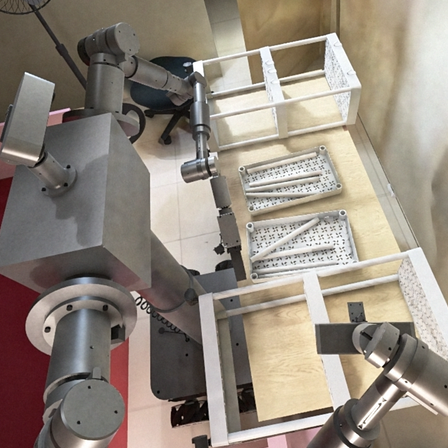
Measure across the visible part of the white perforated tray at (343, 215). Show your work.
True span ≈ 34.1 cm
Edge pixels: (248, 253), (353, 239)
Apparent span = √((353 - 248)² + (253 - 239)²) = 106 px
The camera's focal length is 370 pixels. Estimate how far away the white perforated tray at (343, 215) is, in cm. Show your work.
Depth = focal length × true span / apparent span = 370 × 34.1 / 106 = 119.0 cm
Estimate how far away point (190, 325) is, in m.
1.282
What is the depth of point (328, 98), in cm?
156.0
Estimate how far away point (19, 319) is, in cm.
164.3
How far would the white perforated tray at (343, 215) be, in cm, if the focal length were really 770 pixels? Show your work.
Depth = focal length × true span / apparent span = 770 × 34.1 / 106 = 247.7 cm
